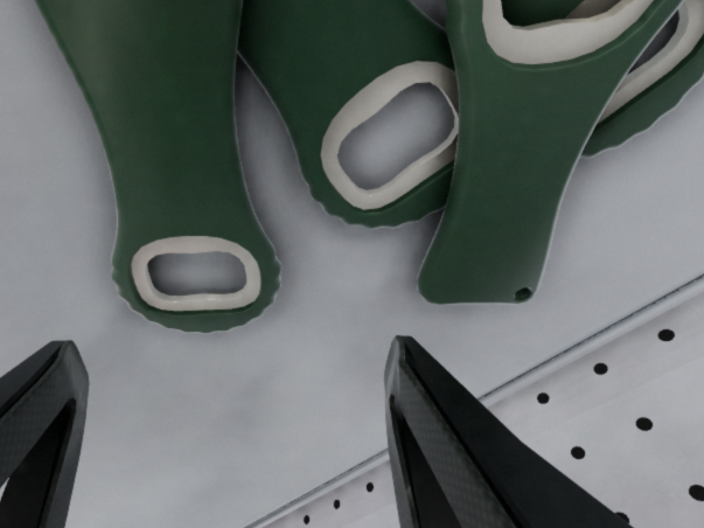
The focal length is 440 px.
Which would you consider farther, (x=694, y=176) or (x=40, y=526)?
(x=694, y=176)

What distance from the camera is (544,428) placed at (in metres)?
0.20

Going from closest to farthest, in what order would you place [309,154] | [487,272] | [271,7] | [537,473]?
[537,473], [271,7], [309,154], [487,272]

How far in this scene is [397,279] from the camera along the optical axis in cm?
14.3

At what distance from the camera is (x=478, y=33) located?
0.09 m

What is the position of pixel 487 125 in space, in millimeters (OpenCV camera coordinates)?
(26, -28, 99)

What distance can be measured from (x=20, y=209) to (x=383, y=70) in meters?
0.09

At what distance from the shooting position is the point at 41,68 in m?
0.08

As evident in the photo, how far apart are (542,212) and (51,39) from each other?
113 mm

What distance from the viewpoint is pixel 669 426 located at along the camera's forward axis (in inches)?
7.00

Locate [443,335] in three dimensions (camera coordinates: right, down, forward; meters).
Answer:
(0.031, 0.027, 0.168)

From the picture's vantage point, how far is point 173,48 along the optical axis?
0.07 metres

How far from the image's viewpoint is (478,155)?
0.10 meters

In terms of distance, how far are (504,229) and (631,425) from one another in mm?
115

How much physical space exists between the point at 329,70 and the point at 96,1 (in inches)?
1.66

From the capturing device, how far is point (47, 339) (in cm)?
12.3

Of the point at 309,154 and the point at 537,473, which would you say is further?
the point at 309,154
